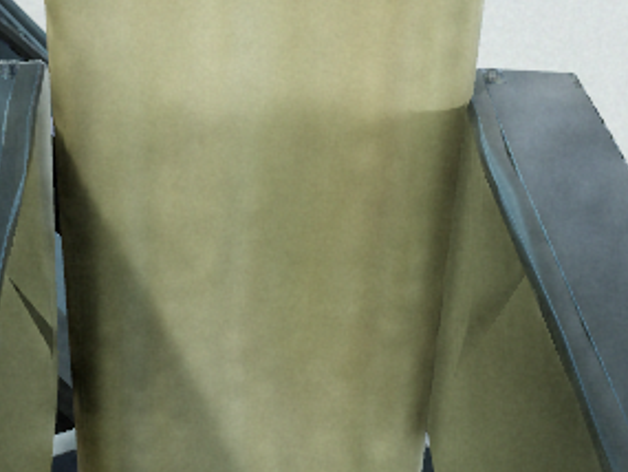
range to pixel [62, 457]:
15.5 cm
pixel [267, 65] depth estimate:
8.0 cm
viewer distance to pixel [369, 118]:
8.2 cm
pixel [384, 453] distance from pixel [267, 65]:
2.6 cm
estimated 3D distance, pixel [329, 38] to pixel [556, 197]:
1.3 cm
